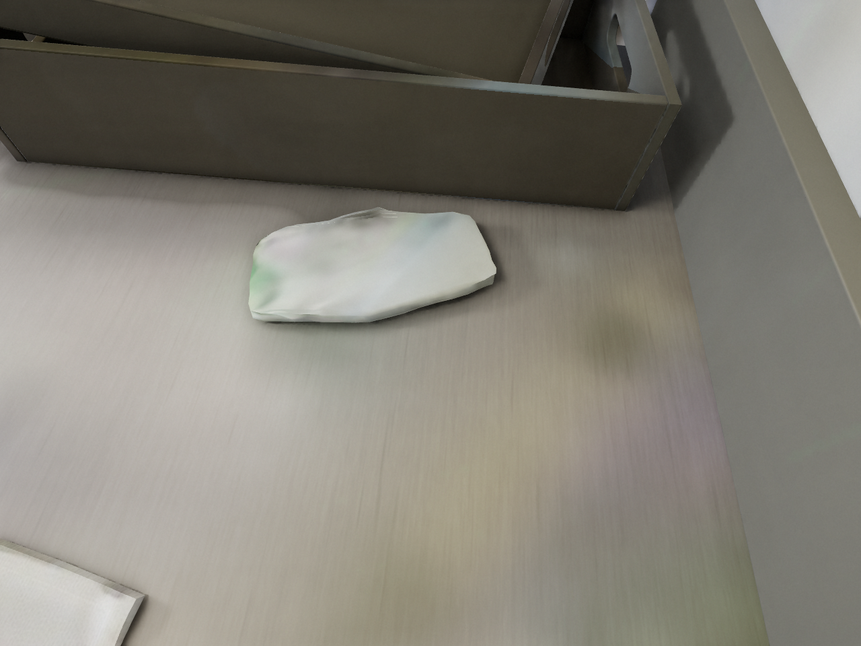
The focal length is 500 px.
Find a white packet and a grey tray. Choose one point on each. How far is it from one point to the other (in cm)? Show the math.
White packet: at (354, 281), depth ≈ 29.9 cm
Grey tray: at (251, 124), depth ≈ 31.3 cm
Offset across the image ≈ 11.9 cm
Depth offset = 31.3 - 29.9 = 1.4 cm
Straight-line distance = √(offset across the image² + depth offset²) = √(11.9² + 1.4²) = 12.0 cm
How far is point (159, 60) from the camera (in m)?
0.281
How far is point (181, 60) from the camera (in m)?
0.281
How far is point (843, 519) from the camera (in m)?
0.191
